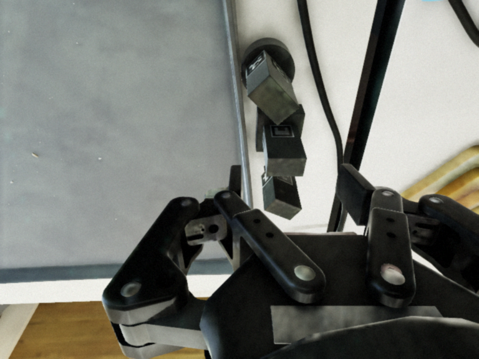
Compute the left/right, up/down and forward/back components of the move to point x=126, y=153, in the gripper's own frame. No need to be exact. Left by 15 cm, down by 3 cm, forward by 10 cm.
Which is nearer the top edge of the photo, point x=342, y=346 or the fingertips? The fingertips.
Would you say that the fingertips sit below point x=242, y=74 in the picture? Yes.
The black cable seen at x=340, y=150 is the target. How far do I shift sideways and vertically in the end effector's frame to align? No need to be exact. Right by 7 cm, down by 2 cm.
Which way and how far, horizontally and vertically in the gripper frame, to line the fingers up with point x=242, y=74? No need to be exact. Left by 3 cm, up by 6 cm.
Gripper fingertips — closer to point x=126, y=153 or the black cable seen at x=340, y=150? The black cable seen at x=340, y=150.
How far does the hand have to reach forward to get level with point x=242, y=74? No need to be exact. Approximately 6 cm.
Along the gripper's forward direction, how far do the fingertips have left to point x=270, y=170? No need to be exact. Approximately 3 cm.
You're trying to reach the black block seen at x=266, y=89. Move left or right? Left.
